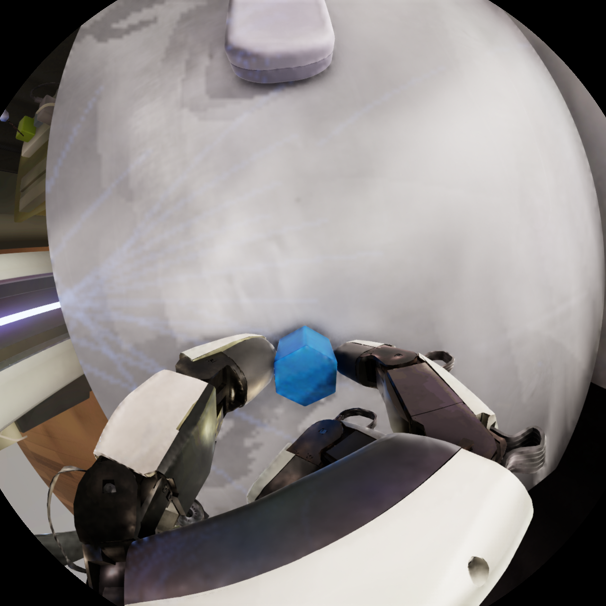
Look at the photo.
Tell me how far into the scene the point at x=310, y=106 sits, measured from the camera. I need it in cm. 11.9 cm
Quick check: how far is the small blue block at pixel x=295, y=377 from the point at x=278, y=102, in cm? 16.3 cm
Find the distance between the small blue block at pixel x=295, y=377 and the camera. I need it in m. 0.112 m
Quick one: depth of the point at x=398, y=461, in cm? 3.4 cm
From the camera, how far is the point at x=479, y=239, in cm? 13.4 cm
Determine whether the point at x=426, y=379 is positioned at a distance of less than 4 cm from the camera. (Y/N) N
